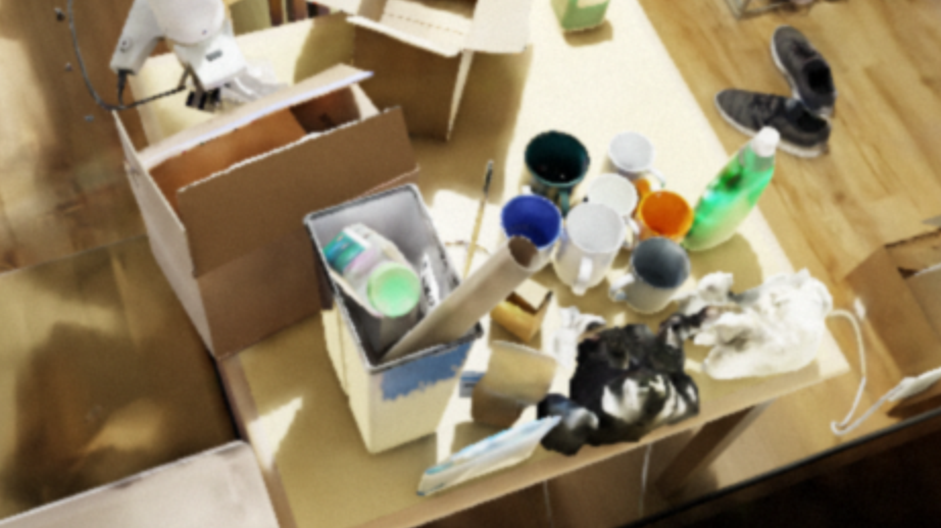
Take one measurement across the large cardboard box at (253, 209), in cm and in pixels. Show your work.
Physical size ≈ 39.4 cm
Endpoints: (149, 241), (416, 161)
Apparent size = √((416 − 149)² + (241 − 161)²) = 279 px
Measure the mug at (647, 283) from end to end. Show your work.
Physical size ≈ 11.9 cm
Endpoints: (632, 309), (673, 242)
Apparent size = √((673 − 632)² + (309 − 242)²) = 79 px
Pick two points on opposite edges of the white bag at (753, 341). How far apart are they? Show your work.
Physical size ≈ 12.7 cm
Endpoints: (750, 289), (755, 374)
Apparent size = √((755 − 750)² + (374 − 289)²) = 85 px
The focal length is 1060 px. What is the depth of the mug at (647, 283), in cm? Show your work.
Distance from the camera = focal length × physical size / apparent size = 1060 × 11.9 / 79 = 159.7 cm
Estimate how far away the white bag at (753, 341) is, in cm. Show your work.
Distance from the camera = focal length × physical size / apparent size = 1060 × 12.7 / 85 = 158.4 cm
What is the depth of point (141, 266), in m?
1.947
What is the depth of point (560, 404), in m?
1.435
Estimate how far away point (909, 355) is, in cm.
235.5
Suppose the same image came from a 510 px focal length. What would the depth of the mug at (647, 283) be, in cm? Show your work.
Distance from the camera = focal length × physical size / apparent size = 510 × 11.9 / 79 = 76.8 cm
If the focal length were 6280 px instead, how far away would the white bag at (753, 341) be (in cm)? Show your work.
Distance from the camera = focal length × physical size / apparent size = 6280 × 12.7 / 85 = 938.3 cm
